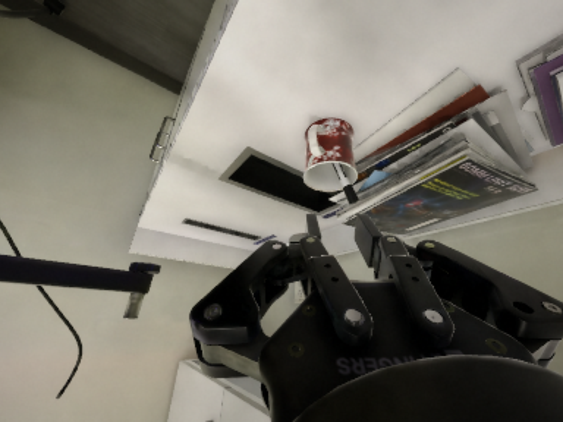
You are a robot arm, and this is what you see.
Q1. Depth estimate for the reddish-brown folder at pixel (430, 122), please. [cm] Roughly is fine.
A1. 37

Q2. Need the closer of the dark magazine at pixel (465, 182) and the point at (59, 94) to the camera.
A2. dark magazine at pixel (465, 182)

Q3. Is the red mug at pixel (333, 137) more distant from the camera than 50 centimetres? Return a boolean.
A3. False

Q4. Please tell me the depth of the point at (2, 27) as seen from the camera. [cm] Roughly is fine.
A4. 98

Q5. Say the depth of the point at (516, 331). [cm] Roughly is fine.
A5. 8

